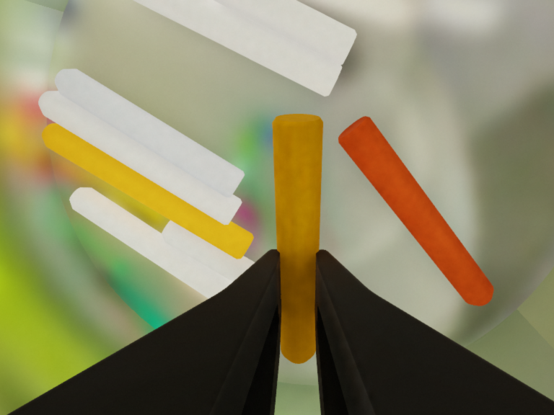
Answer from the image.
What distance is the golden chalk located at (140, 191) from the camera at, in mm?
~114 millimeters

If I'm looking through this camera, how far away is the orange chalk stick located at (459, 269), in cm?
~11.1 centimeters

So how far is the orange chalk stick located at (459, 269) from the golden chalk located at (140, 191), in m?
~0.100 meters

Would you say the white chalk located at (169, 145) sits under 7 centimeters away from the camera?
no

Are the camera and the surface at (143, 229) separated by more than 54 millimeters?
yes

